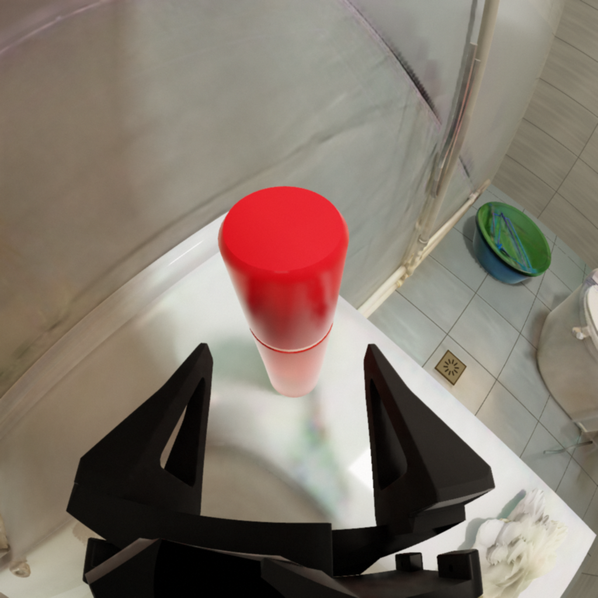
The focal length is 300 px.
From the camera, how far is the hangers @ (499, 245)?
It's 1182 mm away.

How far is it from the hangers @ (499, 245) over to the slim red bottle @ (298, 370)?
It's about 1447 mm.

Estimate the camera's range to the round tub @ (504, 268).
I'd estimate 1156 mm.

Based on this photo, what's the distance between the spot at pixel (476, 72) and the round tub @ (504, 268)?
It comes to 1118 mm.

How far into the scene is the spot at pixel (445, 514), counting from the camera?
Close to 67 mm.

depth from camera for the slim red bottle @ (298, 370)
That's 132 mm.

